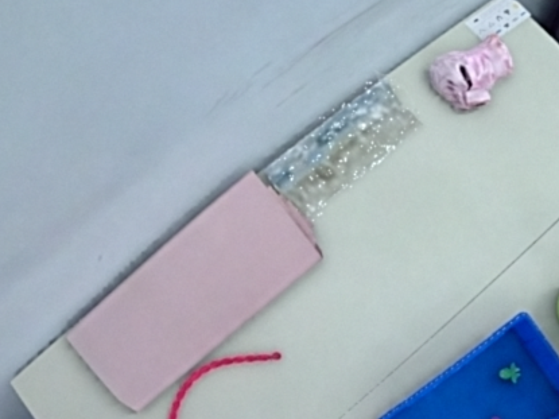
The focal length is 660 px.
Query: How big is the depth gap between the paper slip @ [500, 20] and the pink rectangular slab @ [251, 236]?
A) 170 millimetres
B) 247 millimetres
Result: A
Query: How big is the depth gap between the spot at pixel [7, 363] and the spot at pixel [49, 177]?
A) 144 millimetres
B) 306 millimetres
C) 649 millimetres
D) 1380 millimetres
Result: B
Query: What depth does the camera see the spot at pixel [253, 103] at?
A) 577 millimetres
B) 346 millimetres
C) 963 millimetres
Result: C
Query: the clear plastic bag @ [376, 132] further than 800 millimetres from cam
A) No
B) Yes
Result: B
